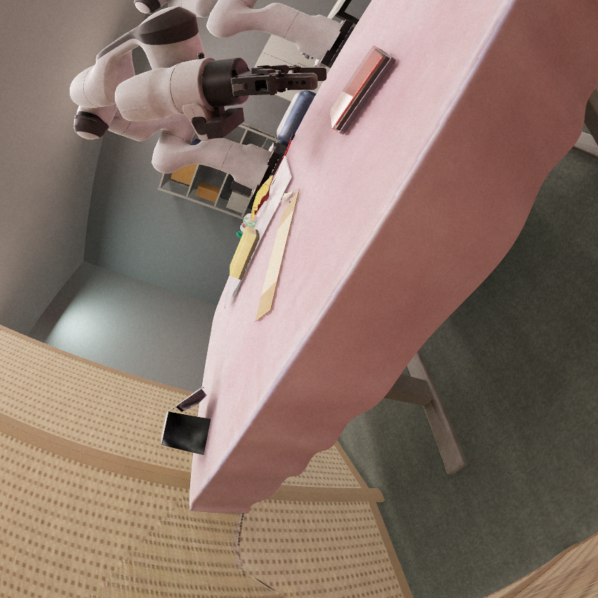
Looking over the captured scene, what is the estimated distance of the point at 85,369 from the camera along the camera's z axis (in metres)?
1.05

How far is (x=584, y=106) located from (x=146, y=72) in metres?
0.56

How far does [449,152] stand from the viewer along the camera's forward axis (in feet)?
0.64

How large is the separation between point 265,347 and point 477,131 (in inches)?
12.83

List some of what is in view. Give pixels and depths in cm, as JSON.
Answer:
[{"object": "zipper pouch", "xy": [283, 175], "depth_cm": 68.2}, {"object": "black box", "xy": [187, 430], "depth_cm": 54.0}, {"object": "curved colorful toy", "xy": [265, 192], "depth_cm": 72.1}, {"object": "yellow sponge", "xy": [253, 235], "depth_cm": 66.9}]

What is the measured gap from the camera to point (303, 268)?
0.35 m

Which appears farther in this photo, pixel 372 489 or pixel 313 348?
pixel 372 489

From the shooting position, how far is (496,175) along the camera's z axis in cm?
21.1

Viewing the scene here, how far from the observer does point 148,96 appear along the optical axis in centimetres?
36.7

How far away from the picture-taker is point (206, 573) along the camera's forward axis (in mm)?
526

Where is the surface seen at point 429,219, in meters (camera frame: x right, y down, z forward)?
(0.101, -0.063, 0.227)

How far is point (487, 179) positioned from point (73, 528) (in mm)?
950

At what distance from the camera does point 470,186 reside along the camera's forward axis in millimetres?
213

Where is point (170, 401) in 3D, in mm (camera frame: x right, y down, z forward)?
(-509, 402, 1138)

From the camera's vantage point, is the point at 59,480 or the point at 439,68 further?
the point at 59,480

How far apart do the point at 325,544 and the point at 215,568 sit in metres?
0.34

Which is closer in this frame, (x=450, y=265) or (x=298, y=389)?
(x=450, y=265)

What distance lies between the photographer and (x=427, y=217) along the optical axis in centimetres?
22.6
